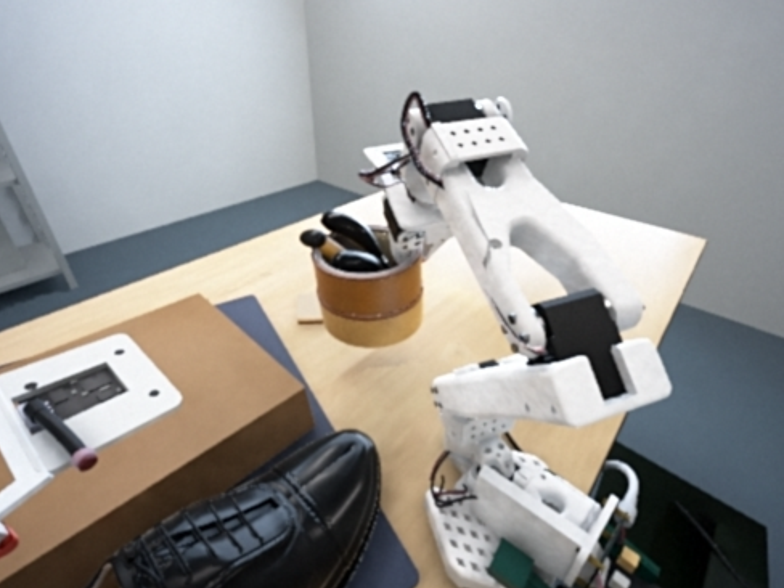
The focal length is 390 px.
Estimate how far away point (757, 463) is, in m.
1.14
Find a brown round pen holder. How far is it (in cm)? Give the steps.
Pixel: (360, 309)
Opposite edges: (316, 294), (422, 278)
Apparent size = √((422 − 316)² + (294 − 278)²) = 107 px
Actual size ≈ 9.9 cm
Distance from the camera = focal length × actual size / apparent size = 390 × 9.9 / 107 = 36.1 cm
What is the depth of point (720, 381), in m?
1.41
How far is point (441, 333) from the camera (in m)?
0.48
